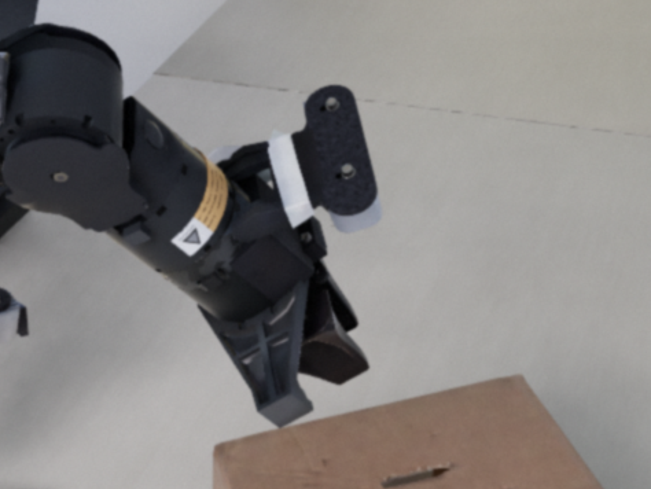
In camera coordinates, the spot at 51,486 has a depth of 100.9 centimetres.
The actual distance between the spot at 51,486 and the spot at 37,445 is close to 4.6 centimetres.
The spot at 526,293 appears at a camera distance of 118.9 centimetres.
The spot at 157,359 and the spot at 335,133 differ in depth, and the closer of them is the spot at 335,133.
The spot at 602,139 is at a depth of 139.9 centimetres.
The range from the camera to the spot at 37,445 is 104.6 centimetres.
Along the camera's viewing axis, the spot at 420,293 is 119.3 centimetres out.
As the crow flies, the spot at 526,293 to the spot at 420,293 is 8.2 centimetres.
